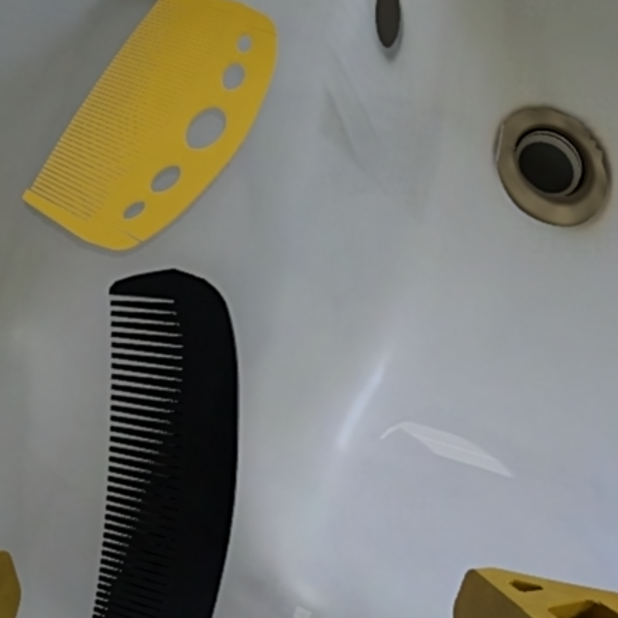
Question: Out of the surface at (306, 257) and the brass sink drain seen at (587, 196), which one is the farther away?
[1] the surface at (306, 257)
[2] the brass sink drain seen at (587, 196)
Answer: 2

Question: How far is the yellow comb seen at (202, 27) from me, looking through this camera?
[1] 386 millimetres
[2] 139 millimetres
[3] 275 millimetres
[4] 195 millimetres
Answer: 2

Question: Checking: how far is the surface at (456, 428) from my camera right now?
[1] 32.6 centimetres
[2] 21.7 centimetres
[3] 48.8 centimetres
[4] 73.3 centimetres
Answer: 2

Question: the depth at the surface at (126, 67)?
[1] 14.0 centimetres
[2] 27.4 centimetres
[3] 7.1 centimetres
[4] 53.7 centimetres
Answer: 1

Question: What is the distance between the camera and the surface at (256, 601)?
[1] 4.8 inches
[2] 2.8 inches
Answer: 1

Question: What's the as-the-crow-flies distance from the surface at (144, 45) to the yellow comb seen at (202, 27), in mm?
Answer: 19 millimetres

